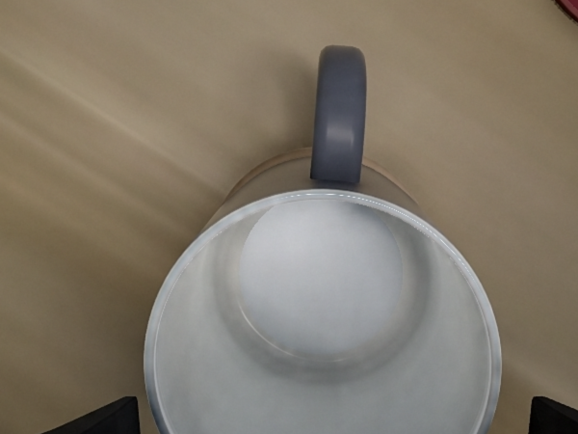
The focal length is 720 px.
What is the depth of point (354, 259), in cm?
24.2
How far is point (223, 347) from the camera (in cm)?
23.2
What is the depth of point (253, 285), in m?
0.244
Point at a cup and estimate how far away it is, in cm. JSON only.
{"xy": [290, 290], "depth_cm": 24.4}
